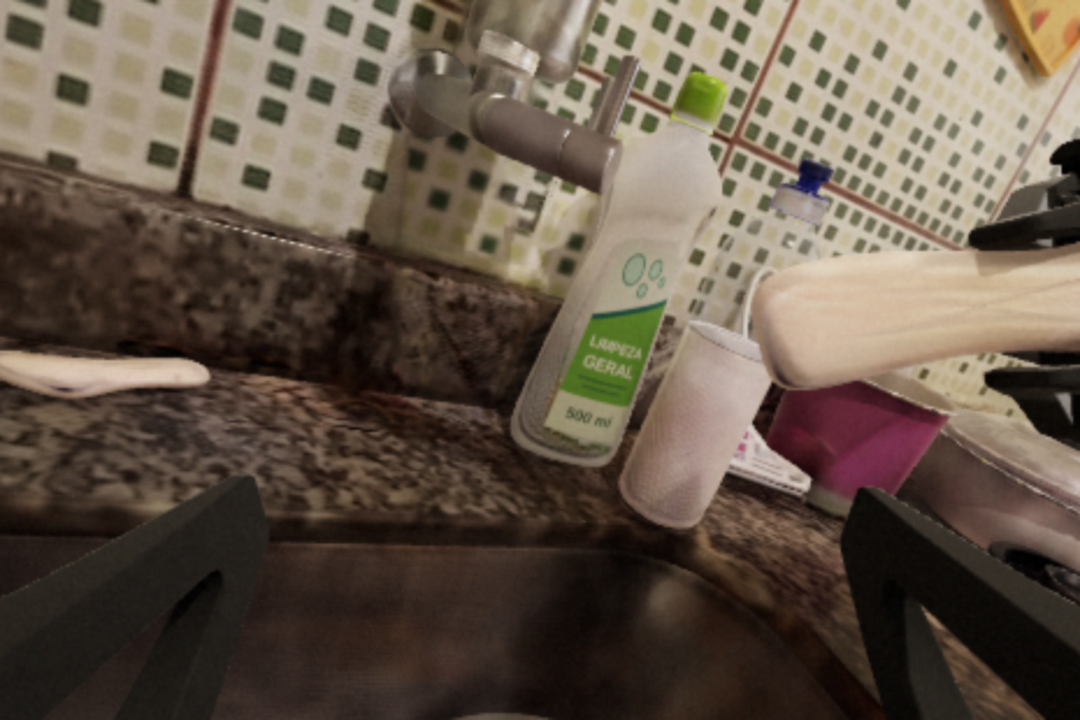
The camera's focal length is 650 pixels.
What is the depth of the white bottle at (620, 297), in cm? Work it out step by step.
Real size ≈ 21.1 cm
Endpoints: (552, 459), (693, 127)
Size in the image = √((693 − 552)² + (459 − 127)²) = 361 px
Depth = focal length × real size / size in the image = 650 × 21.1 / 361 = 38.0 cm
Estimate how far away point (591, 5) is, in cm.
29.6
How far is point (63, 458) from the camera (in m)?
0.253
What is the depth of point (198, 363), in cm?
34.3
